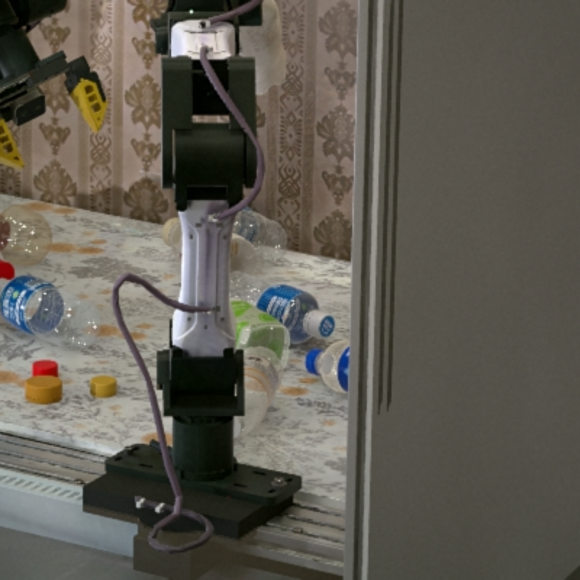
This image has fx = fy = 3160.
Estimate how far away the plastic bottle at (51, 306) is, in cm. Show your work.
Real span ≈ 6.2 cm
Endpoints: (37, 337), (61, 288)
Apparent span = √((61 - 37)² + (337 - 288)²) = 55 px
Distance from the camera = focal length · real span / apparent span = 3160 · 6.2 / 55 = 356.2 cm
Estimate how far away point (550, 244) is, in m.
3.108
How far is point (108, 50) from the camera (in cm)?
409.2
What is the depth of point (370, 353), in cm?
277.5
